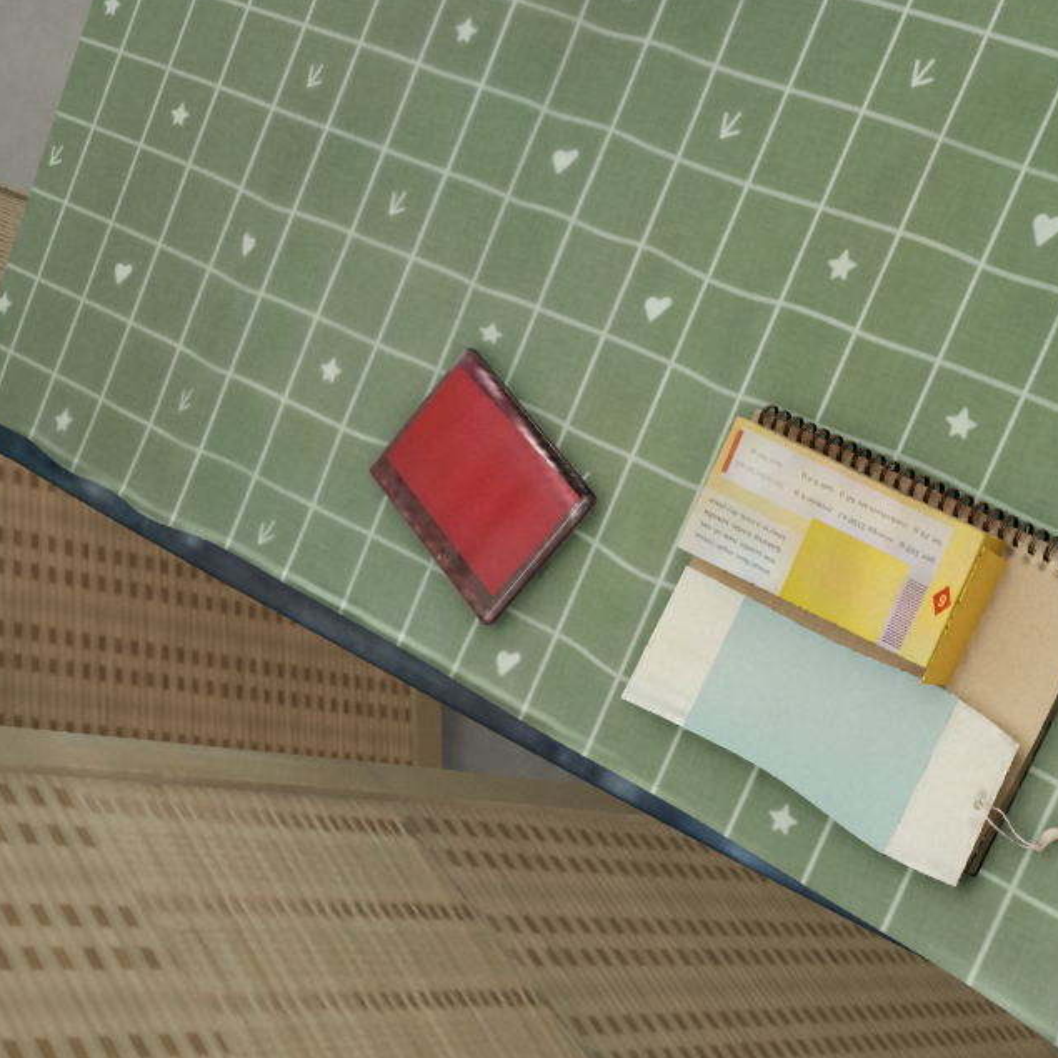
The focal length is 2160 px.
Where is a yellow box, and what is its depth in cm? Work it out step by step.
Position in the image: (833, 558)
Endpoints: (813, 613), (877, 479)
Apparent size = sqrt((877 - 813)^2 + (613 - 479)^2) = 148 px
Physical size ≈ 6.7 cm
Depth = focal length * physical size / apparent size = 2160 * 6.7 / 148 = 97.8 cm
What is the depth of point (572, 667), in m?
1.109
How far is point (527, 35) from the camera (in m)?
1.162
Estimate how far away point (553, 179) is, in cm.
114.3
